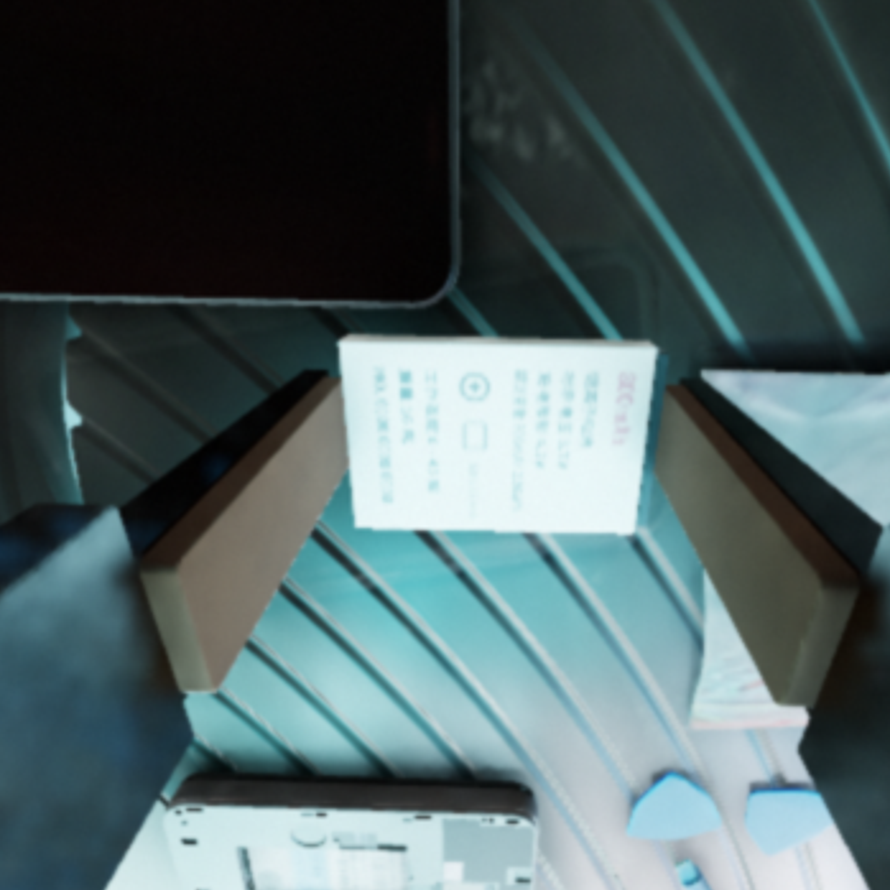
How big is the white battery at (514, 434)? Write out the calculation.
True size ≈ 5.1 cm
Opposite edges: (346, 431), (657, 437)
Size in the image = √((657 - 346)² + (437 - 431)²) = 311 px
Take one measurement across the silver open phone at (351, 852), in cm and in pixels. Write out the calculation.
True size ≈ 11.1 cm
Opposite edges: (171, 847), (535, 858)
Size in the image = √((535 - 171)² + (858 - 847)²) = 364 px
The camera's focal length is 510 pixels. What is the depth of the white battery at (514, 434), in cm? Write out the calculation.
Depth = focal length · true size / size in the image = 510 · 5.1 / 311 = 8.4 cm
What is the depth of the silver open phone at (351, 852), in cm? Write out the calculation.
Depth = focal length · true size / size in the image = 510 · 11.1 / 364 = 15.6 cm
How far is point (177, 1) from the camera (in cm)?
8.6
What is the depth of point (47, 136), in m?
0.093
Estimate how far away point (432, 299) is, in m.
0.102
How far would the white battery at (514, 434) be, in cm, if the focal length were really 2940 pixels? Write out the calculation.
Depth = focal length · true size / size in the image = 2940 · 5.1 / 311 = 48.2 cm
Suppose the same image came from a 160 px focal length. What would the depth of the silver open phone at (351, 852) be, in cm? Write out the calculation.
Depth = focal length · true size / size in the image = 160 · 11.1 / 364 = 4.9 cm
